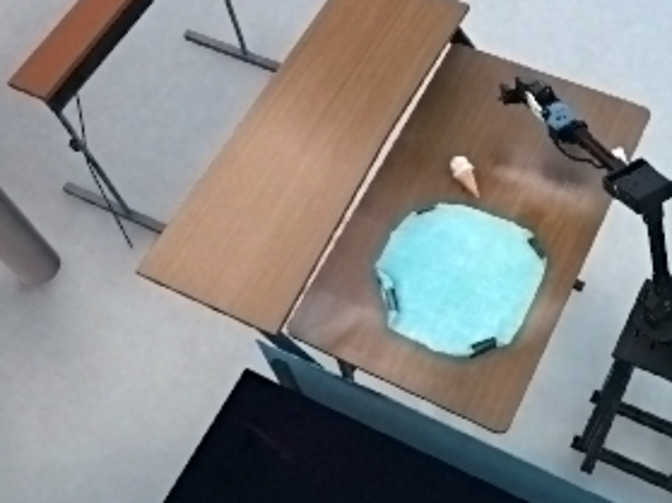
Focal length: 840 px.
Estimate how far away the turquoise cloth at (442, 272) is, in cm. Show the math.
Actual size ≈ 30.9 cm
Edges: (385, 247), (527, 311)
Apparent size = √((527 − 385)² + (311 − 247)²) = 156 px
Distance from the camera = focal length × actual size ÷ apparent size = 840 × 30.9 ÷ 156 = 166.4 cm
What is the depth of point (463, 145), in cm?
177.7
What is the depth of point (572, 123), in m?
1.492
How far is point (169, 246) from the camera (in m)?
1.553
